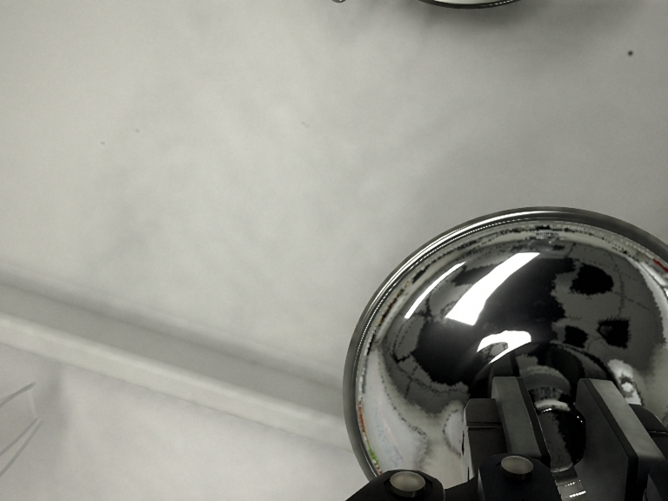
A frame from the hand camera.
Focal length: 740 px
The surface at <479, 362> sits 16.3 cm from the camera.
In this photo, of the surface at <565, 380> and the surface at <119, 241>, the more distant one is the surface at <119, 241>.
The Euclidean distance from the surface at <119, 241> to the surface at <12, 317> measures 4.7 cm.
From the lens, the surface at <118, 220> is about 29.1 cm away.
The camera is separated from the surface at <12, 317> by 27.9 cm.
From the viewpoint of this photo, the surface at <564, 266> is 15.9 cm away.
